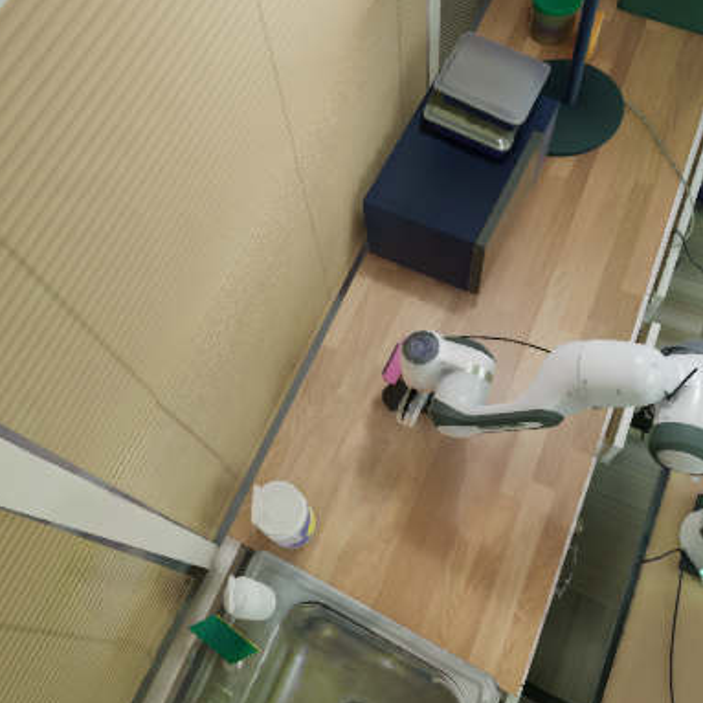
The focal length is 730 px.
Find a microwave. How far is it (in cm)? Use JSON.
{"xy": [459, 212], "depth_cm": 157.3}
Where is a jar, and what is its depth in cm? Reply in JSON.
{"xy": [549, 22], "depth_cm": 196.0}
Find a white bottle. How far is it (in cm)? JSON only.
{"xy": [261, 601], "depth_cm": 137.7}
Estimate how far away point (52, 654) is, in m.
1.099
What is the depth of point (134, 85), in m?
0.812
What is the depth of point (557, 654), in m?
2.159
